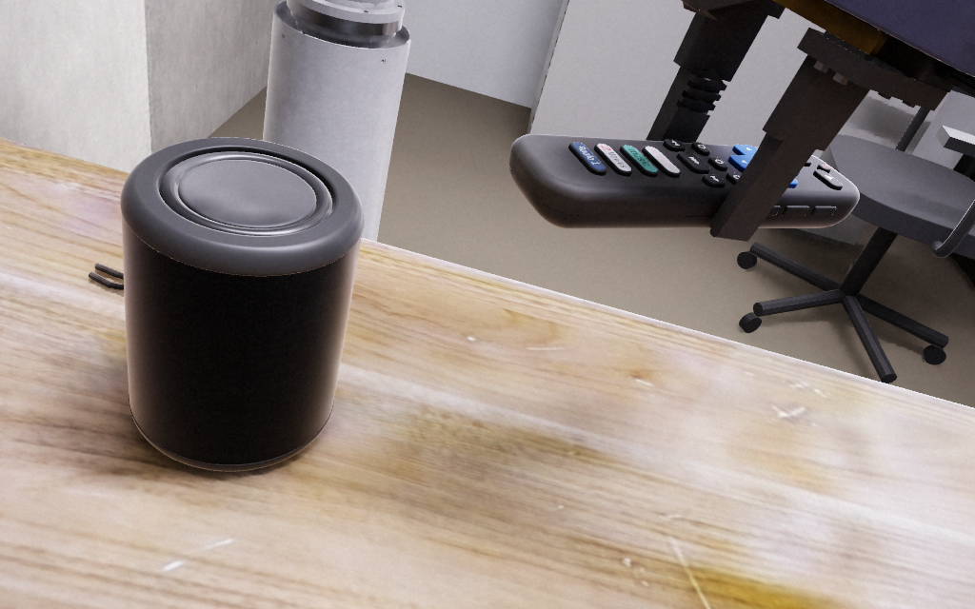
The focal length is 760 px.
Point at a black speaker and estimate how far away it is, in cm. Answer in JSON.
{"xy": [256, 273], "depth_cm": 23.3}
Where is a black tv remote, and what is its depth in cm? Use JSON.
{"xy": [612, 175], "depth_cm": 24.3}
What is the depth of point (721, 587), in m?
0.30
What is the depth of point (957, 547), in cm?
35.3
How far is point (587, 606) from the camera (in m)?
0.28
